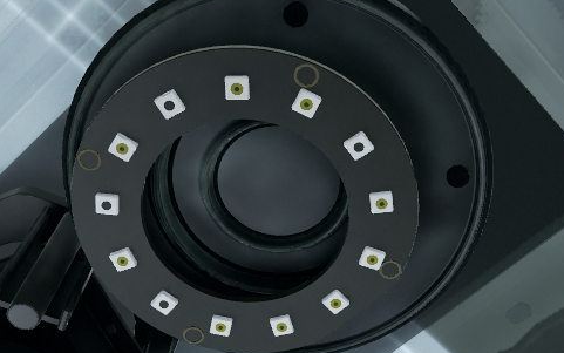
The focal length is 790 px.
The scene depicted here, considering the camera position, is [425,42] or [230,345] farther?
[230,345]

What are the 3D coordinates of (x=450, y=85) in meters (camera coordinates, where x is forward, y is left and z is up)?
(0.124, -0.027, 0.015)

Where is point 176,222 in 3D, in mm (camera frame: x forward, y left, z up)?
(140, 19, -8)

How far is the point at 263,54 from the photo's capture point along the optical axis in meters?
0.118

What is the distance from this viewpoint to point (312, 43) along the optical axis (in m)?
0.123

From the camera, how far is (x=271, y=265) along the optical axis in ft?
0.472

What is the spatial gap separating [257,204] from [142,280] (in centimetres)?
2.4

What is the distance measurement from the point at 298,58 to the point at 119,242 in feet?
0.145

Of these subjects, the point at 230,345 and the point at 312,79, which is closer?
the point at 312,79

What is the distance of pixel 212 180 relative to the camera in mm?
137

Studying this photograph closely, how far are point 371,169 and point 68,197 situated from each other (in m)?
0.052

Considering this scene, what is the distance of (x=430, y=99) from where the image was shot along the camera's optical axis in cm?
12.6

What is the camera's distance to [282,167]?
0.136 m

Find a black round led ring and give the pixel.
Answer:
(286, 97)

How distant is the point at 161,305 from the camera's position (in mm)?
138

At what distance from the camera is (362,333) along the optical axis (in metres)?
0.147

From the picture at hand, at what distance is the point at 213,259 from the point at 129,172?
0.083ft
